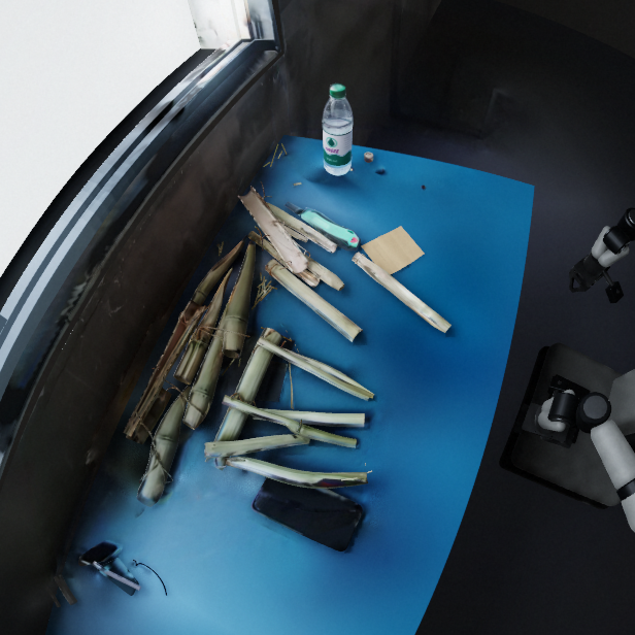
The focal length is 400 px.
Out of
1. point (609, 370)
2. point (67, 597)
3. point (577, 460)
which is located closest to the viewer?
point (67, 597)

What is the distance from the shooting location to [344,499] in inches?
22.65

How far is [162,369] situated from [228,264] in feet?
0.786

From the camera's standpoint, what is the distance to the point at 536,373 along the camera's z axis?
1.261 metres

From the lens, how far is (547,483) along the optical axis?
109.9 centimetres

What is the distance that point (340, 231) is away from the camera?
2.537 feet

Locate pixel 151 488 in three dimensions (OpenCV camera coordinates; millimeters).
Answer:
(-276, 279, 572)

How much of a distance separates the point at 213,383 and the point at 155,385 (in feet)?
0.343

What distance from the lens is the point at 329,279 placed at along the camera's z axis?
71.9 cm

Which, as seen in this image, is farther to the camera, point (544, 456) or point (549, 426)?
point (544, 456)

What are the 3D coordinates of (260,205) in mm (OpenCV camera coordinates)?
(-123, -236, 813)

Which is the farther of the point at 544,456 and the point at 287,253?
the point at 544,456

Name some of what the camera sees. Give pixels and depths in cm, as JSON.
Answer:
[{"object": "thin beige sheet", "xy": [397, 240], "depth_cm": 77.6}, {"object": "pale bamboo stick", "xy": [304, 295], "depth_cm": 71.0}, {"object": "clear water bottle", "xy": [338, 130], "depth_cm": 74.2}, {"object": "black phone", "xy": [336, 515], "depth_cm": 56.5}]

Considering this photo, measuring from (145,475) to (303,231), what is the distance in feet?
1.775

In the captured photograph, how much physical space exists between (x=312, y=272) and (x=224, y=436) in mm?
339

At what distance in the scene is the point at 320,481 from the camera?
0.557 meters

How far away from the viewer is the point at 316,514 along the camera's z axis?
1.861 feet

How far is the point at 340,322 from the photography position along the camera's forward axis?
2.239 ft
